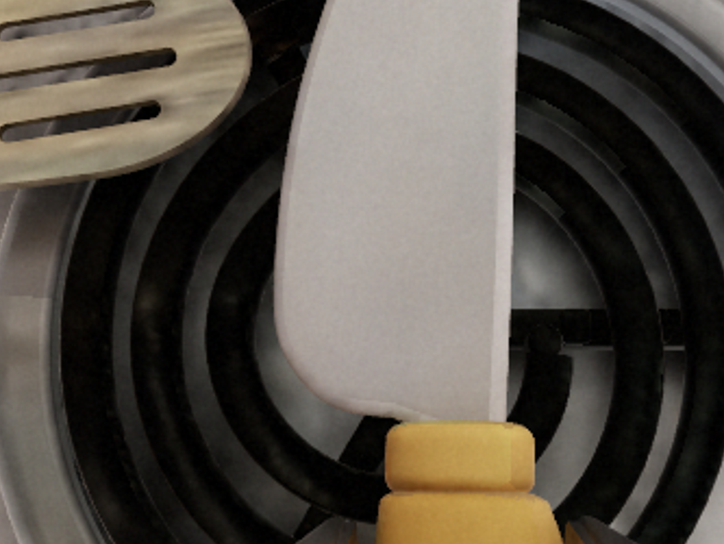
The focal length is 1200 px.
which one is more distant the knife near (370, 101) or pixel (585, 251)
pixel (585, 251)
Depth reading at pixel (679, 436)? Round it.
16 centimetres
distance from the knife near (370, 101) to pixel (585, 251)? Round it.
5 centimetres
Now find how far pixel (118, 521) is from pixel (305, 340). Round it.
5 centimetres
